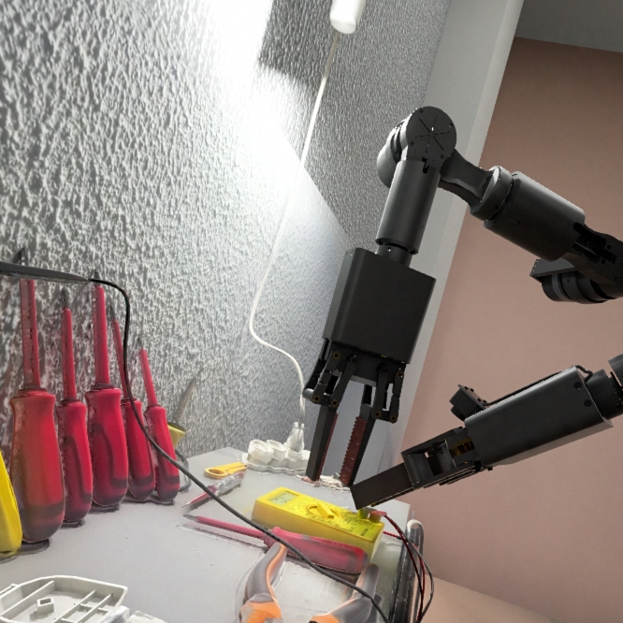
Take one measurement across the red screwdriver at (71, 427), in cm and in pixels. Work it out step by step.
Physical size ≈ 16.9 cm
Endpoints: (61, 307), (80, 519)
Apparent size = sqrt((80 - 61)^2 + (519 - 307)^2) = 213 px
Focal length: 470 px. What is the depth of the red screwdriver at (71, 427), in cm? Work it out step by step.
Distance = focal length * physical size / apparent size = 470 * 16.9 / 213 = 37.3 cm
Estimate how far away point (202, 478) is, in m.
0.56
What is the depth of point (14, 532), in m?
0.30
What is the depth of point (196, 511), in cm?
45.7
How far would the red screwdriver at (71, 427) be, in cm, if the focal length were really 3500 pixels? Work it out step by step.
Distance = focal length * physical size / apparent size = 3500 * 16.9 / 213 = 277.7 cm
